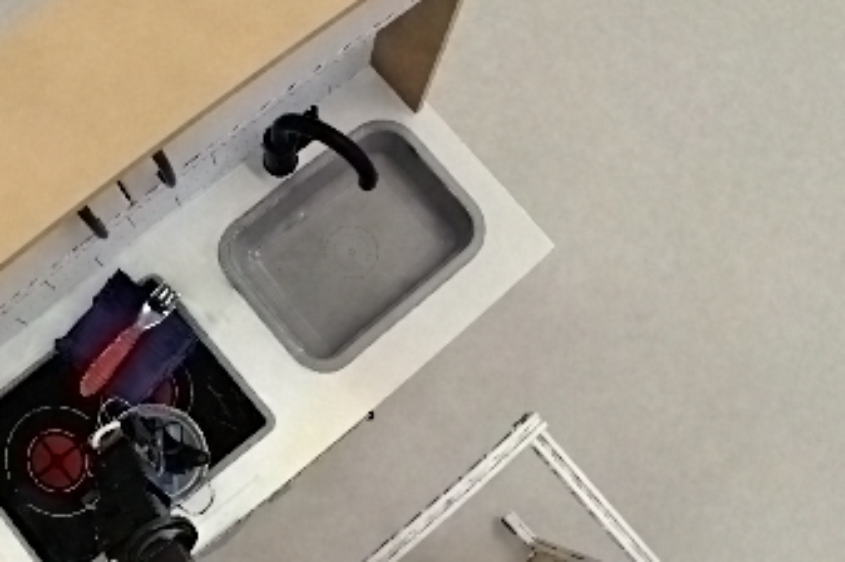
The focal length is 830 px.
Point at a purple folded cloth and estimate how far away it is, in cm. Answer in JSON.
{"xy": [169, 342], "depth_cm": 76.8}
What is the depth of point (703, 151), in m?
1.658
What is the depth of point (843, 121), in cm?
172.0
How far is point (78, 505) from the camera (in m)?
0.727
